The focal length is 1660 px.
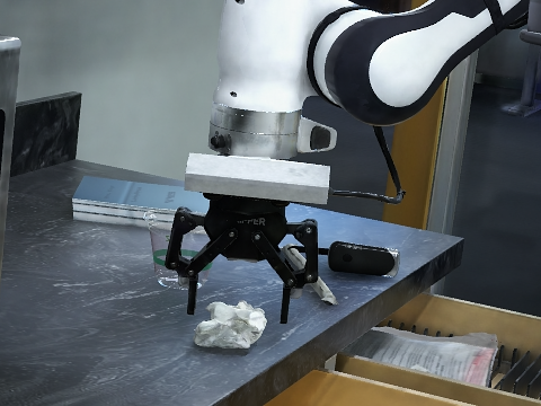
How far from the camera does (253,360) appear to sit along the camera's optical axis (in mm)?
1629

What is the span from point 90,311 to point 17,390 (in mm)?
266

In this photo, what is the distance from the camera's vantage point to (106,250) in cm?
197.0

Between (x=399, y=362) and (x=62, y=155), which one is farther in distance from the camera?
(x=62, y=155)

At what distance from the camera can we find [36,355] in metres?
1.563

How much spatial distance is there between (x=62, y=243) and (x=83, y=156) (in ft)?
1.822

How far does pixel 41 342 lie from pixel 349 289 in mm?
455

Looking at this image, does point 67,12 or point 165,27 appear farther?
point 165,27

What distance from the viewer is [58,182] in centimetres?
230.1

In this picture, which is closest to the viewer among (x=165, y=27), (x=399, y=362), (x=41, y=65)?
(x=399, y=362)

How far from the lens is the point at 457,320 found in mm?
2218

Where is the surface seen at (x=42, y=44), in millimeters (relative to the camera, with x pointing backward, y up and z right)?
(-2338, 224, -322)

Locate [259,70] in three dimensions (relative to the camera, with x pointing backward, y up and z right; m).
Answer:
(-1.552, 0.124, -0.010)

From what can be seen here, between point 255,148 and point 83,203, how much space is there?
1.888 ft

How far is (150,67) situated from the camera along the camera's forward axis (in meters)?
2.680

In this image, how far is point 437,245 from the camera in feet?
7.220

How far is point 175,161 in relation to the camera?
111.92 inches
